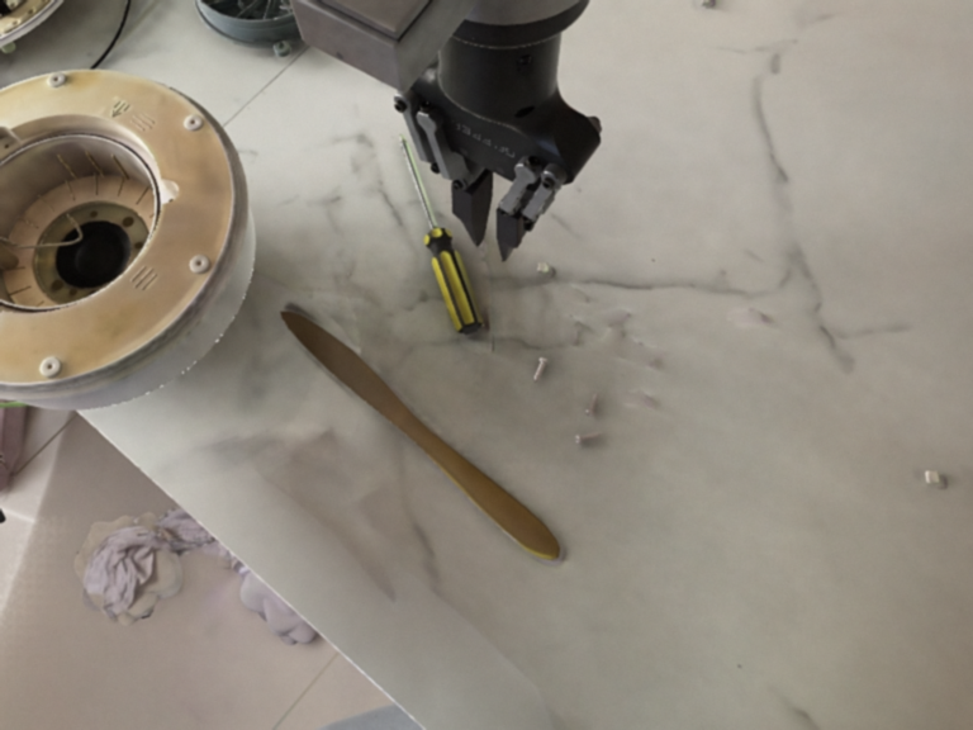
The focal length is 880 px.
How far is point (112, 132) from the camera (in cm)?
47.8
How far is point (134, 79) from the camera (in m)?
0.485
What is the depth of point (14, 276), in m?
0.488
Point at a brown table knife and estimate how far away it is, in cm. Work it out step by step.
Position in the image: (512, 510)
Edge pixels: (288, 311), (556, 557)
Apparent span = √((556 − 288)² + (557 − 311)²) = 364 px
Real span ≈ 21.6 cm
Depth = focal length × real span / apparent span = 880 × 21.6 / 364 = 52.2 cm
